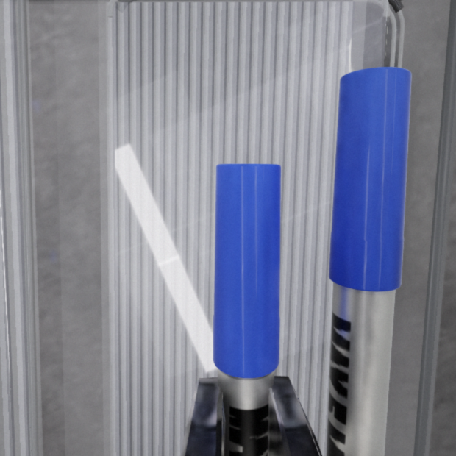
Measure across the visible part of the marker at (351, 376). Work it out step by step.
True size ~ 1.3 cm
Endpoints: (329, 375), (388, 379)
Apparent size = sqrt((388 - 329)**2 + (379 - 375)**2) = 59 px
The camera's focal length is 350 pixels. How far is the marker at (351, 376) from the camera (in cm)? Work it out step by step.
Distance from the camera = focal length * true size / apparent size = 350 * 1.3 / 59 = 7.7 cm
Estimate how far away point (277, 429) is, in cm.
6.9
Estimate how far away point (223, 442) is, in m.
0.074
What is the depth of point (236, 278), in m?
0.076
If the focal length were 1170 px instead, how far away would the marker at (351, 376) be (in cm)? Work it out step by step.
Distance from the camera = focal length * true size / apparent size = 1170 * 1.3 / 59 = 25.8 cm
